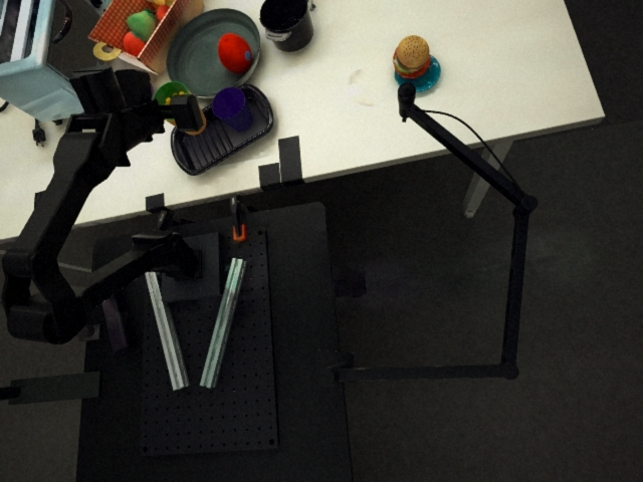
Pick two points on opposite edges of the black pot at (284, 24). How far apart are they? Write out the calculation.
True span ≈ 11.7 cm
Opposite edges: (263, 26), (313, 26)
Span in pixels = 313 - 263 = 50 px
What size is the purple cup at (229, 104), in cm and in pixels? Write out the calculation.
True span ≈ 9.7 cm
Opposite edges: (222, 90), (242, 131)
Span in pixels = √((242 - 222)² + (131 - 90)²) = 46 px
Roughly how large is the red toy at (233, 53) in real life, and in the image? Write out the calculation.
True span ≈ 7.5 cm
Opposite edges: (218, 53), (250, 53)
Span in pixels = 250 - 218 = 32 px
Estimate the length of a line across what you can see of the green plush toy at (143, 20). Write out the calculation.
True span ≈ 6.9 cm
Opposite edges: (135, 32), (151, 11)
Span in pixels = √((151 - 135)² + (32 - 11)²) = 26 px
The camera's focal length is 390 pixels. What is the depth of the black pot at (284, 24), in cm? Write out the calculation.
Depth = focal length × true span / span in pixels = 390 × 11.7 / 50 = 91.3 cm
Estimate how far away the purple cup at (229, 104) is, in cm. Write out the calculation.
Depth = focal length × true span / span in pixels = 390 × 9.7 / 46 = 82.2 cm
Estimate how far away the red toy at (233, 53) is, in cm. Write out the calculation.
Depth = focal length × true span / span in pixels = 390 × 7.5 / 32 = 91.4 cm
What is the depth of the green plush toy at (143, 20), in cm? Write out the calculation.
Depth = focal length × true span / span in pixels = 390 × 6.9 / 26 = 103.5 cm
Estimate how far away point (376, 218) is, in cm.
160.6
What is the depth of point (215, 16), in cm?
99.1
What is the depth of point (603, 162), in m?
1.469
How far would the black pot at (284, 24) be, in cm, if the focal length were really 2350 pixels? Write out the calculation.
Depth = focal length × true span / span in pixels = 2350 × 11.7 / 50 = 549.9 cm
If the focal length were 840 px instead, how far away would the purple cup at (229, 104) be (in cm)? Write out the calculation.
Depth = focal length × true span / span in pixels = 840 × 9.7 / 46 = 177.1 cm
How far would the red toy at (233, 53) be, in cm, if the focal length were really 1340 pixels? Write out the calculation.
Depth = focal length × true span / span in pixels = 1340 × 7.5 / 32 = 314.1 cm
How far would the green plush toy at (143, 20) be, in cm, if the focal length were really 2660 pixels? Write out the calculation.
Depth = focal length × true span / span in pixels = 2660 × 6.9 / 26 = 705.9 cm
